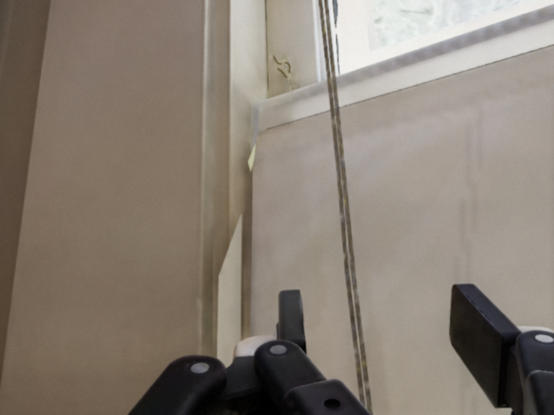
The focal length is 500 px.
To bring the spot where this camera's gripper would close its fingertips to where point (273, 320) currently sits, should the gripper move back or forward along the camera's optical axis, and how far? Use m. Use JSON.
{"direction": "forward", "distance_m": 0.080}

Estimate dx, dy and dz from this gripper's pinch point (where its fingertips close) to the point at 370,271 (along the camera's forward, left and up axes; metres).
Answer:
(0.066, -0.011, 0.005)

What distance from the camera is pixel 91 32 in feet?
1.174

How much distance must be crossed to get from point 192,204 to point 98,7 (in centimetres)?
18.8

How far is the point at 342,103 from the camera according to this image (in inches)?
11.20

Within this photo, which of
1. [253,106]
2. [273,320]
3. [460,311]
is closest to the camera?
[460,311]

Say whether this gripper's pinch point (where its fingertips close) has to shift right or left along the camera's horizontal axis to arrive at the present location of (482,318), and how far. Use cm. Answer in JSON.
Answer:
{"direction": "right", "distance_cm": 2.4}

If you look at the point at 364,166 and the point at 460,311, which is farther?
the point at 364,166

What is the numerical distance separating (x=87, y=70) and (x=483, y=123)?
26.2 centimetres

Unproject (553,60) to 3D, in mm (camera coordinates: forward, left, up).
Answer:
(227, -126, 67)

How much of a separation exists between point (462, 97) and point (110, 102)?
0.715 feet

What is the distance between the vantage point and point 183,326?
0.254 metres

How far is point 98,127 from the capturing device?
0.326 meters

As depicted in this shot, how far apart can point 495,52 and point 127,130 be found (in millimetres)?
214

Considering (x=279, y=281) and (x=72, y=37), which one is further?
(x=72, y=37)

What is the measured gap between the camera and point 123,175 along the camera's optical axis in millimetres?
304

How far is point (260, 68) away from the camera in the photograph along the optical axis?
13.39 inches

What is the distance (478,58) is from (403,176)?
71 mm

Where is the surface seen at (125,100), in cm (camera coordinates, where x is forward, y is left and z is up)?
(32.1, 9.7, 6.9)

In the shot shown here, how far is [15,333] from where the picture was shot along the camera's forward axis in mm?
311

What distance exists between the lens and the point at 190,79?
0.300 m

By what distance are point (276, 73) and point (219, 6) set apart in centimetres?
5.6

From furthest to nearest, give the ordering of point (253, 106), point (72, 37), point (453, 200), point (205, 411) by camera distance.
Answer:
1. point (72, 37)
2. point (253, 106)
3. point (453, 200)
4. point (205, 411)

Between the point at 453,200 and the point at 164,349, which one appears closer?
the point at 453,200

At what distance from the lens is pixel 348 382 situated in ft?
0.725

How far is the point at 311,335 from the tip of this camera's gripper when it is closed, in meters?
0.075

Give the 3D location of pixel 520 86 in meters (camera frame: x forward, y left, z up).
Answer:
(0.229, -0.112, 0.055)
